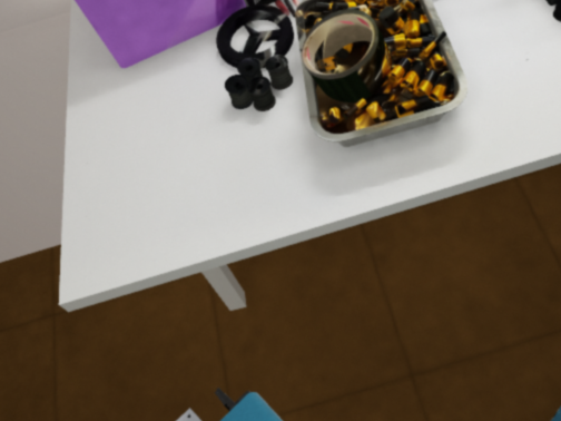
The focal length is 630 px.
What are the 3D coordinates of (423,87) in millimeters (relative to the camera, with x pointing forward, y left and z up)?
(707, -164, 141)

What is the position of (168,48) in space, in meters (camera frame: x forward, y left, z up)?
(0.912, 0.159, 0.232)

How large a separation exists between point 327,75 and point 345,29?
8.3cm

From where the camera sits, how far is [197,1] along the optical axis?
2.828 ft

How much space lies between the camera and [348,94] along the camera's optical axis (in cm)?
71.8

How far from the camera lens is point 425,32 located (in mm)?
765

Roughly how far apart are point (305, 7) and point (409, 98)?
21.3 centimetres

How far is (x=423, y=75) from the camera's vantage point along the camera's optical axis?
73.1 cm

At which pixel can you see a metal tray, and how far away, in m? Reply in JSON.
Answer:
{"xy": [353, 140], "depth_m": 0.736}

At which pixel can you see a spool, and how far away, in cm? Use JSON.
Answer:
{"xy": [238, 85], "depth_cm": 81.4}

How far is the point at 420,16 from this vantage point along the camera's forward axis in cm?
76.7

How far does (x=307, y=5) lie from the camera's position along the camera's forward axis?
0.829 metres

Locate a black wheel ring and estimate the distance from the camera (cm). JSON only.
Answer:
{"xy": [282, 49], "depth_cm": 84.8}

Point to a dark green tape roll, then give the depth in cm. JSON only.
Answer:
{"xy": [347, 32], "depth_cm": 75.0}

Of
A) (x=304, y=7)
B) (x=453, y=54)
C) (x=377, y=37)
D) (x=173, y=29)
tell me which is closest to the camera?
(x=377, y=37)

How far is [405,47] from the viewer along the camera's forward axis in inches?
29.50

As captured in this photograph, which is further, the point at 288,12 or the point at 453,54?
the point at 288,12

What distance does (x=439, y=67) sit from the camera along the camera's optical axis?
73.5 cm

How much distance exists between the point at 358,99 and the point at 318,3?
0.175 meters

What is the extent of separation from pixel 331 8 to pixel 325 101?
15.9 cm

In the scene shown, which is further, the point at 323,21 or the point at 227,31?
the point at 227,31
